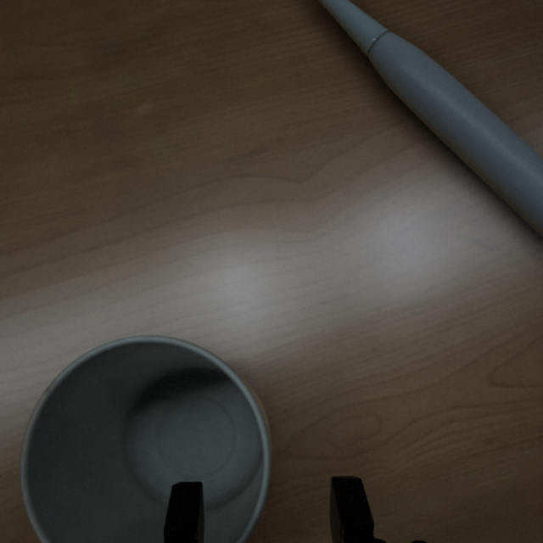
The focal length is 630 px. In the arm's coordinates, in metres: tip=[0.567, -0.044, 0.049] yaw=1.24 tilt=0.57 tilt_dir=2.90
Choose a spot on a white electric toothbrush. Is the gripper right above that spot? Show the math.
White electric toothbrush: at (422, 87)
Spot straight below the gripper: (276, 459)
Offset right in the image: about 0.071 m
Offset up in the image: about 0.162 m
Image right, in the arm's axes = (cos(yaw), sin(yaw)) = (cos(1.24), sin(1.24)) = (0.325, 0.946)
Image up, in the arm's axes = (-sin(yaw), cos(yaw)) = (-0.946, 0.325)
Move = offset right * image right + offset up * image up = 0.071 * (0.325, 0.946) + 0.162 * (-0.946, 0.325) = (-0.130, 0.120) m
Goal = tip + move = (0.567, -0.044) + (-0.130, 0.120) = (0.437, 0.076) m
Length of the move = sqrt((-0.130)^2 + 0.120^2) = 0.177 m
Lined up (within 0.02 m)? 0.177 >= 0.02, so no
